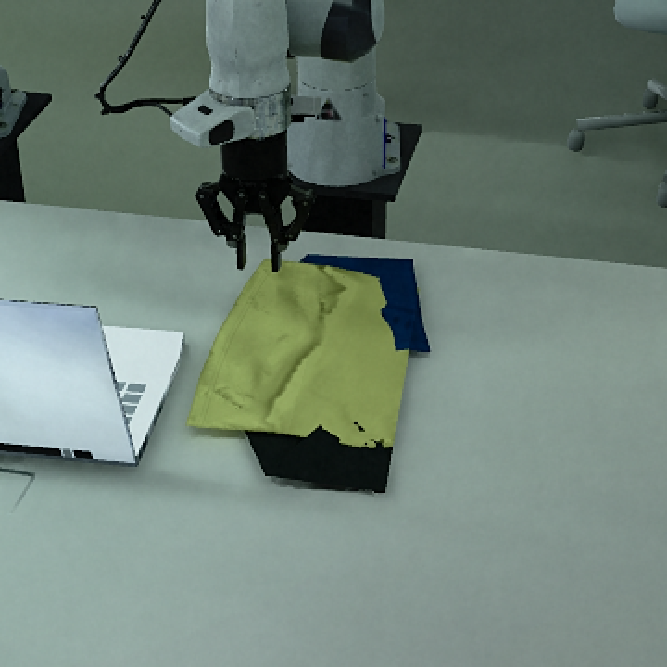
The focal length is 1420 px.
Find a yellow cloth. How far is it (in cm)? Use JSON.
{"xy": [310, 334], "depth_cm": 169.4}
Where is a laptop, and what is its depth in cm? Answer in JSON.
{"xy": [78, 412], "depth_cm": 144.9}
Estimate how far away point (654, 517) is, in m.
1.44
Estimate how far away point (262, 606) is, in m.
1.34
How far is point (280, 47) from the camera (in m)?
1.50
